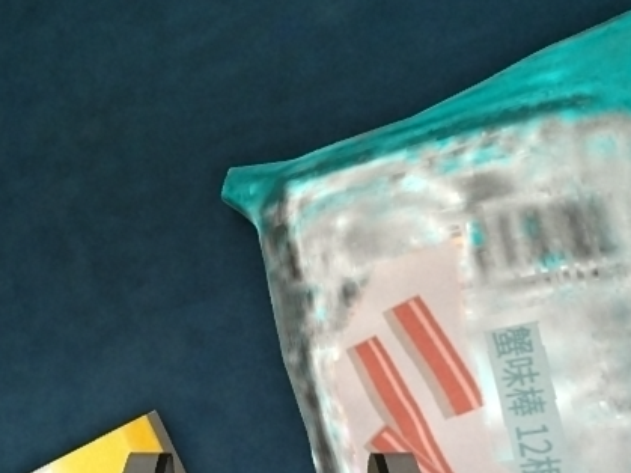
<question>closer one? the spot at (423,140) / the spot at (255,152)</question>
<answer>the spot at (423,140)</answer>
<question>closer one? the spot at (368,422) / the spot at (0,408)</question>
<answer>the spot at (368,422)</answer>
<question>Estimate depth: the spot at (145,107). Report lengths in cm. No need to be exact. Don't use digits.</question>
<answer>twenty-seven centimetres</answer>
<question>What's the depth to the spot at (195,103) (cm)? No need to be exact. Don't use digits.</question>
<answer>twenty-seven centimetres</answer>
